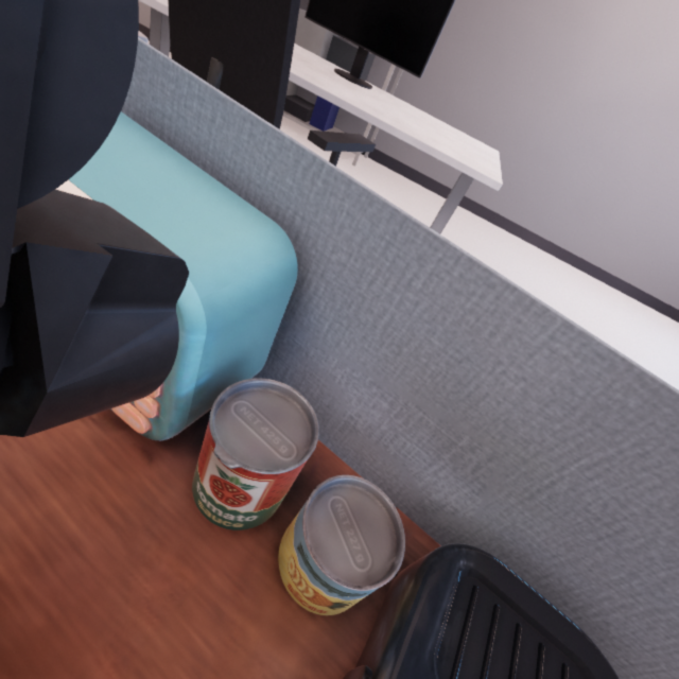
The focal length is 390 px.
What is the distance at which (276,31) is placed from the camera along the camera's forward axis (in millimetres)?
885

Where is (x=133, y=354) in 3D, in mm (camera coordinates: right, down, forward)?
(-65, 5, 122)

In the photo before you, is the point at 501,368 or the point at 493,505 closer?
the point at 501,368

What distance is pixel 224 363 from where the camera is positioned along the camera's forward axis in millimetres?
250

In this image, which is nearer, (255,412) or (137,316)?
(137,316)

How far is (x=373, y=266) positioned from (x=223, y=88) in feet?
3.638

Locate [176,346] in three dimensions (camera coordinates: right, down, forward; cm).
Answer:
(-6.0, 0.3, 14.2)

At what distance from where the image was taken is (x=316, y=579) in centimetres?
21.4

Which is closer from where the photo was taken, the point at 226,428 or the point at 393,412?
the point at 226,428

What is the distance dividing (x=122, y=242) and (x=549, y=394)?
0.220 meters

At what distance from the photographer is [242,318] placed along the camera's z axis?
23.3 centimetres

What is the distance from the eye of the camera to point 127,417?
264 mm

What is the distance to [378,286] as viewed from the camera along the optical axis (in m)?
0.251

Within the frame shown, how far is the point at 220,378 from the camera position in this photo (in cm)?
26.0

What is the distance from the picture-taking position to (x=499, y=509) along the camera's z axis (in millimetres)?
272

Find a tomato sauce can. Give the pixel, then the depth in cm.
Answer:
[216, 506], 23.9 cm

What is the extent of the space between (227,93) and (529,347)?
1.176m

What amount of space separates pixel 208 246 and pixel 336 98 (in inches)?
57.68
